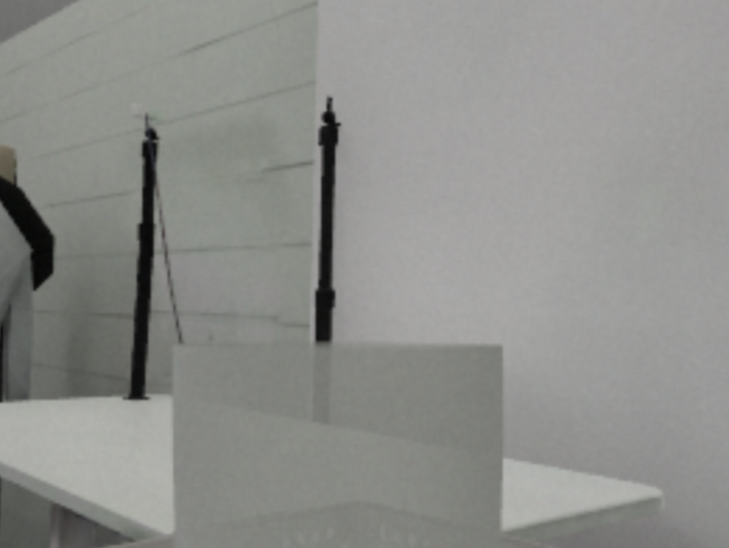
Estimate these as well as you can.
Operator: What's the depth to pixel x=68, y=527 in m? Roughly is fine. Return JSON.
Robot: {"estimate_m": 1.5}
Operator: From the camera, how far is pixel x=322, y=272 in m? Roughly is fine. Return JSON.
Robot: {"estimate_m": 1.5}
Operator: Where along the depth axis is pixel x=328, y=124, counting from the camera in m? Roughly is fine. Return JSON.
Robot: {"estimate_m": 1.5}
Operator: Please compare pixel x=12, y=437 and pixel x=624, y=504 and say which is nearer to the camera. Return JSON.
Robot: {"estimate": "pixel x=624, y=504"}
Operator: Not the pixel distance, the real one: how far is pixel x=62, y=499 from pixel x=155, y=415 in m? Roughly is fine. Return JSON.
Robot: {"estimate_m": 0.6}
